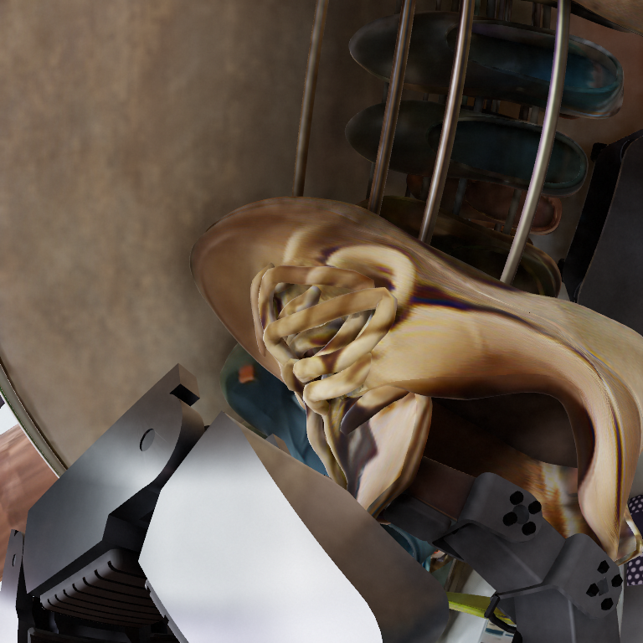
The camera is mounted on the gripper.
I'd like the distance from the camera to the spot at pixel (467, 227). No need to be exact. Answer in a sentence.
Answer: Looking through the camera, the spot at pixel (467, 227) is about 11 in away.
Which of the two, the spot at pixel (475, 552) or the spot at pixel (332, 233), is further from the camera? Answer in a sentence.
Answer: Ranking the spot at pixel (475, 552) and the spot at pixel (332, 233) by depth, the farther comes out as the spot at pixel (332, 233).
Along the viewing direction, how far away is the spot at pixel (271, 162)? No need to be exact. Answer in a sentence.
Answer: The range from the camera to the spot at pixel (271, 162) is 10 in.
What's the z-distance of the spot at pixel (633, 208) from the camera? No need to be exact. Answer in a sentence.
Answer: Measured from the camera, the spot at pixel (633, 208) is 12 in away.
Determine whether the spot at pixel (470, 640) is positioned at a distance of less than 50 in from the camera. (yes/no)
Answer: Yes.
